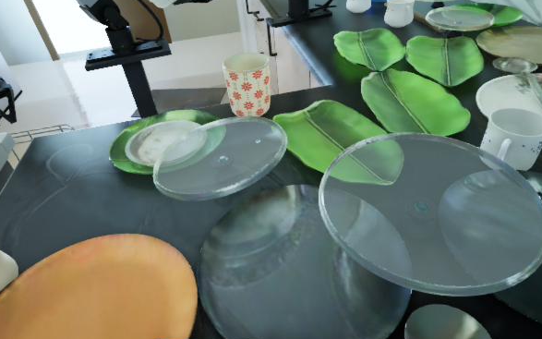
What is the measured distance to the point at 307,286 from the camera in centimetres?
36.3

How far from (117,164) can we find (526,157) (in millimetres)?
562

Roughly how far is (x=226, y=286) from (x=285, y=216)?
116 millimetres

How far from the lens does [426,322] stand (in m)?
0.314

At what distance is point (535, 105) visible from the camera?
1.928 feet

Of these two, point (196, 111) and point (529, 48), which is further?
point (529, 48)

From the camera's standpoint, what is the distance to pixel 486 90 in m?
0.624

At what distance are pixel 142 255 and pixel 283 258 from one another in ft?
0.536

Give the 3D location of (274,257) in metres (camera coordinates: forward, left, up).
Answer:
(0.395, -0.004, -0.099)

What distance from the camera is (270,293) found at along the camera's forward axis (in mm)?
361

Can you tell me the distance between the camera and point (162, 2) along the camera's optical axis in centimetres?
58.9

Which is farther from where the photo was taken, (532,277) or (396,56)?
(396,56)

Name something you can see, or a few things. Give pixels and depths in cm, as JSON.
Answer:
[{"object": "glass lid", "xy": [388, 198], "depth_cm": 40.4}, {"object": "white floral mug", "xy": [511, 144], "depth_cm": 43.7}, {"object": "green leaf platter", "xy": [448, 63], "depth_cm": 74.1}]

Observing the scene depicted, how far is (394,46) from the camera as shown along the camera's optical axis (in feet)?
2.652

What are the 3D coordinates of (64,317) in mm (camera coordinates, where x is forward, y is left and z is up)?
(360, 212, -151)

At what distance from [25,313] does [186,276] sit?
0.171 m

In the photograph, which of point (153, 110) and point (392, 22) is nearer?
point (392, 22)

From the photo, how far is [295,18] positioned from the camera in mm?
1044
